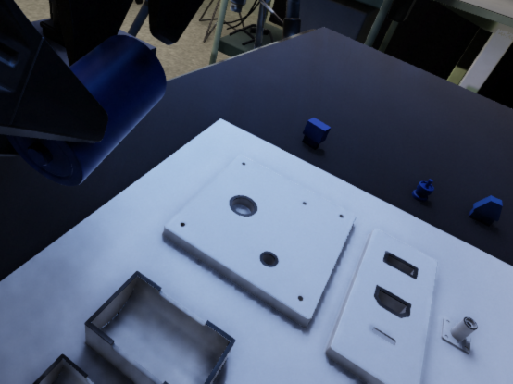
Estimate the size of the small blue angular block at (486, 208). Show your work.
Real span ~ 2.8 cm
Endpoints: (480, 222), (493, 196)
Span in the image = sqrt((493 - 480)**2 + (222 - 196)**2) = 29 px
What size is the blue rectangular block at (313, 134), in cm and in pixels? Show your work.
Real span ~ 2.8 cm
Endpoints: (307, 145), (321, 122)
Span in the image = sqrt((321 - 307)**2 + (145 - 122)**2) = 27 px
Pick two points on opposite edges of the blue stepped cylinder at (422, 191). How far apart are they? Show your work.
Real span ~ 2.3 cm
Endpoints: (416, 199), (432, 179)
Span in the image = sqrt((432 - 416)**2 + (199 - 179)**2) = 26 px
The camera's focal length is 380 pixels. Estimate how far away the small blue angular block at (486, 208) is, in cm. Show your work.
Distance = focal length * real span / span in the image = 380 * 2.8 / 29 = 36.7 cm
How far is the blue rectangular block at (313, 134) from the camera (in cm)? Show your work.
Distance = focal length * real span / span in the image = 380 * 2.8 / 27 = 39.4 cm
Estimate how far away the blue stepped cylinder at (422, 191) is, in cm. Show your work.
Distance = focal length * real span / span in the image = 380 * 2.3 / 26 = 33.6 cm
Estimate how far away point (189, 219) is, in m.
0.268
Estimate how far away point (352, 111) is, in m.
0.480
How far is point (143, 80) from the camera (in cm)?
15.2
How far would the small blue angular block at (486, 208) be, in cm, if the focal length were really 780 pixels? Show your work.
Distance = focal length * real span / span in the image = 780 * 2.8 / 29 = 75.3 cm
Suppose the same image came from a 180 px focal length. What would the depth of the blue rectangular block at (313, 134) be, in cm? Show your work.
Distance = focal length * real span / span in the image = 180 * 2.8 / 27 = 18.7 cm
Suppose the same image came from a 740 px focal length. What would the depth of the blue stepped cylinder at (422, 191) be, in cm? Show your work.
Distance = focal length * real span / span in the image = 740 * 2.3 / 26 = 65.5 cm
